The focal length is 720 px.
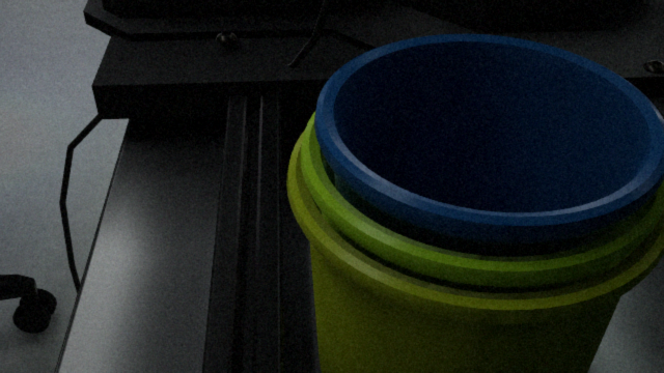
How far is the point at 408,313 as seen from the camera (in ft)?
0.465

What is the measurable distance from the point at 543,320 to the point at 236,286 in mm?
96

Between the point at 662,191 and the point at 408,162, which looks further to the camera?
the point at 408,162

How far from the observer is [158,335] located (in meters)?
0.212

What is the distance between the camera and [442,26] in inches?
12.14

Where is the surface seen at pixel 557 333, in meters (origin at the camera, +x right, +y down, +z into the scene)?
(0.045, 0.029, 0.143)

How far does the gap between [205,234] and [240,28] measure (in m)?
0.102

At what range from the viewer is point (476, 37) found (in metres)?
0.178

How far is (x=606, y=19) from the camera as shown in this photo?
30.3 centimetres

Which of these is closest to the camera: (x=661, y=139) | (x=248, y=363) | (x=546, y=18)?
(x=661, y=139)

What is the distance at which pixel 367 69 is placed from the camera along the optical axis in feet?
0.557

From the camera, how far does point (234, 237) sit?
0.216 m

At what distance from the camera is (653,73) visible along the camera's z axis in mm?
278

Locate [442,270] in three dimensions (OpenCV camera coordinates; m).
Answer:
(0.020, 0.015, 0.130)

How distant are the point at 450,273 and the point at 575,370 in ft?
0.167

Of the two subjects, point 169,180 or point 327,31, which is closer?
point 169,180

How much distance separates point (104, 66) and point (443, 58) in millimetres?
161
